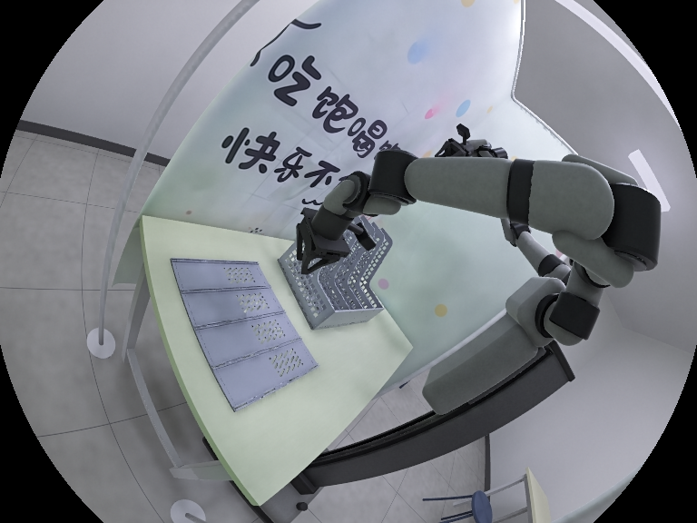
| lens-to-grey panel at [202, 296] distance | 43.0 centimetres |
| lens-to-spot at pixel [248, 271] distance | 59.5 centimetres |
| lens-to-spot at pixel [271, 471] distance | 28.0 centimetres |
| lens-to-spot at pixel [82, 301] distance | 61.4 centimetres |
| lens-to-spot at pixel [224, 402] distance | 32.0 centimetres |
| lens-to-spot at pixel [208, 234] distance | 56.1 centimetres |
